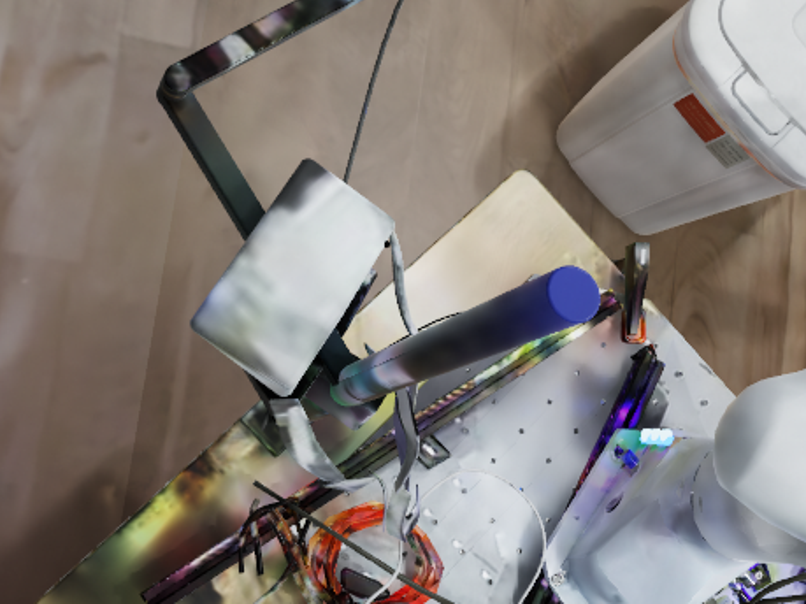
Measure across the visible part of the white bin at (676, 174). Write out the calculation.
True size ≈ 26.8 cm
Edges: (616, 63), (705, 217)
Size in pixels = √((705 − 616)² + (217 − 63)²) = 178 px
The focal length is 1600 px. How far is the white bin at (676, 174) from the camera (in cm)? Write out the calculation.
Depth = focal length × true size / size in pixels = 1600 × 26.8 / 178 = 240.9 cm
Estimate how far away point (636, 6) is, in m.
2.633
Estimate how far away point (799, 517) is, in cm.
119.1
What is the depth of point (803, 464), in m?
1.175
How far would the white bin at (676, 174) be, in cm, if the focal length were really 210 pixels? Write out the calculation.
Depth = focal length × true size / size in pixels = 210 × 26.8 / 178 = 31.6 cm
